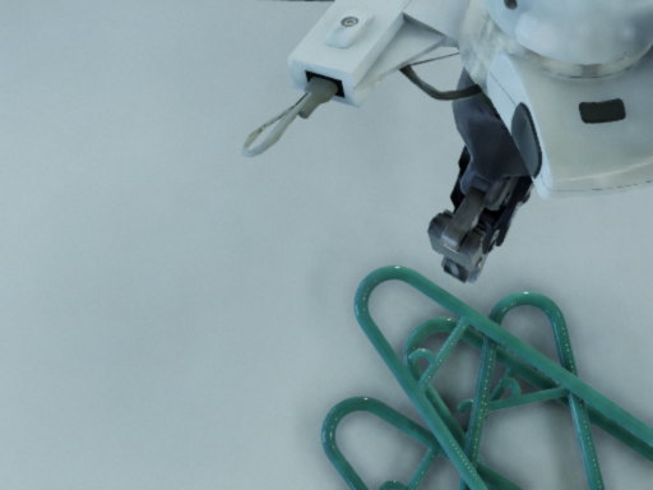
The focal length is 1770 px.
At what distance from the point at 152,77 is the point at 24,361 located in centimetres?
19.1

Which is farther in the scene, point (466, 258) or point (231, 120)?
point (231, 120)

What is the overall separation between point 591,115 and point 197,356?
361mm

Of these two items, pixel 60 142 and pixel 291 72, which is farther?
pixel 60 142

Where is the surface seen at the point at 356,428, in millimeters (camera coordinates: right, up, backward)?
(18, -109, -1049)

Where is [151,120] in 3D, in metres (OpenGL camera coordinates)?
(-0.108, 0.077, -1.091)

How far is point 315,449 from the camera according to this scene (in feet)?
3.441

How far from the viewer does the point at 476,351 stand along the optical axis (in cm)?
105.1

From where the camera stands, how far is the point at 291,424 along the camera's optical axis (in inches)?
41.43

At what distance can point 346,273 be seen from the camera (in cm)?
106.5

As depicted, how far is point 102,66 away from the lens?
3.607 ft

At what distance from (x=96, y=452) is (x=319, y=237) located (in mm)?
186

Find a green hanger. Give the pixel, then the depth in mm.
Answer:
(468, 470), 1005 mm

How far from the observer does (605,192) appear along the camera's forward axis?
79.1 centimetres

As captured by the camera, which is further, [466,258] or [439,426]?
[439,426]

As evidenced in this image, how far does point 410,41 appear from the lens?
838 mm

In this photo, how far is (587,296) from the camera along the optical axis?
105.1 centimetres

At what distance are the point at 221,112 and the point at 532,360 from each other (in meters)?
0.246
